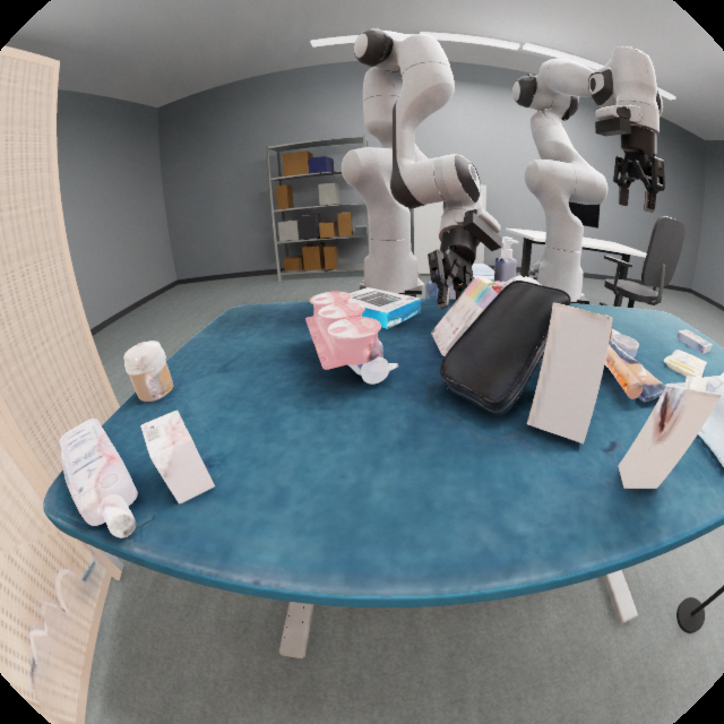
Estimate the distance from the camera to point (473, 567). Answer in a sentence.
It's 8.6 inches away.
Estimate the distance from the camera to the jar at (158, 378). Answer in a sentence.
It's 17.5 inches away.
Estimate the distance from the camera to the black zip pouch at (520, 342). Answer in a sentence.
It's 15.3 inches away.
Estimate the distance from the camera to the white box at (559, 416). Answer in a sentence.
It's 13.1 inches away.
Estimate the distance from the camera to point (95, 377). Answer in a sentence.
It's 34.3 inches away.
